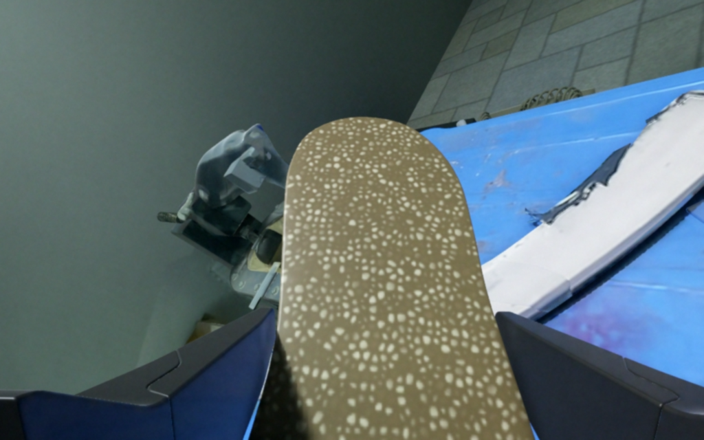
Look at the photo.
Query: I need to point straight at the long curved whitish-pink strip located at [605, 227]. How much left/right, how much up/down in millimeters?
Result: Right 127 mm, up 12 mm.
Query: What is the forward (approach-axis) distance from the jaw tips to the long curved whitish-pink strip located at [605, 227] in millimeters?
Result: 82 mm.
